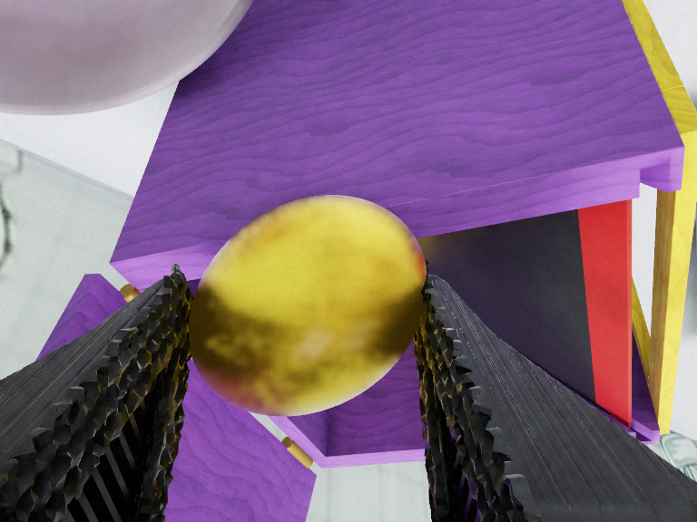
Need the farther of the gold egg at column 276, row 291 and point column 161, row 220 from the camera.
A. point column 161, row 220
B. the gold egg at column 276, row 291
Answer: A. point column 161, row 220
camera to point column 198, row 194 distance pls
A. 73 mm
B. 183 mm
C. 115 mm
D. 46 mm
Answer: B. 183 mm
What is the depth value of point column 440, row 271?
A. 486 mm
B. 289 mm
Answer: B. 289 mm
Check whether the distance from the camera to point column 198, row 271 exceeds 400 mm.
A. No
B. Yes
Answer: A. No
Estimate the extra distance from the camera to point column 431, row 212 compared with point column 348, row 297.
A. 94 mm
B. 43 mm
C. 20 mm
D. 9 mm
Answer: B. 43 mm
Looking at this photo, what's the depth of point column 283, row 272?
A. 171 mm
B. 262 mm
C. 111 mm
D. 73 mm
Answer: C. 111 mm
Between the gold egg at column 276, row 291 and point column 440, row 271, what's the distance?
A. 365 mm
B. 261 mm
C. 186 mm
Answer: C. 186 mm
